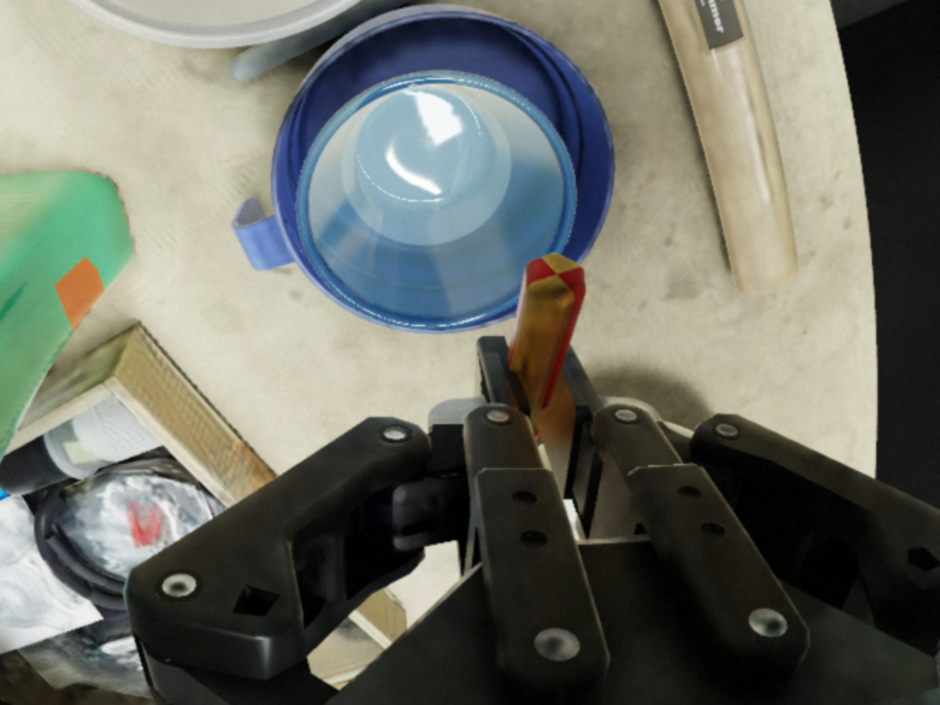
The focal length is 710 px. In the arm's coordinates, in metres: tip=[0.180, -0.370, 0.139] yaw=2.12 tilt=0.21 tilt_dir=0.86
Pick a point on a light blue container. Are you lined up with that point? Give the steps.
Light blue container: pixel (477, 203)
Going straight down, the gripper lands at: (463, 212)
Error right in the image ≈ 0.005 m
Error up in the image ≈ 0.004 m
Image right, in the arm's axes = (cos(yaw), sin(yaw)) = (cos(2.12), sin(2.12)) = (-0.522, 0.853)
Image up, in the arm's axes = (-sin(yaw), cos(yaw)) = (-0.853, -0.522)
Move = error right × image right + error up × image up = 0.005 × (-0.522, 0.853) + 0.004 × (-0.853, -0.522) = (-0.006, 0.002) m
Target = tip + move = (0.180, -0.370) + (-0.006, 0.002) = (0.174, -0.368) m
Distance to move = √((-0.006)² + 0.002²) = 0.006 m
Lined up (within 0.02 m)? 0.006 < 0.02, so yes
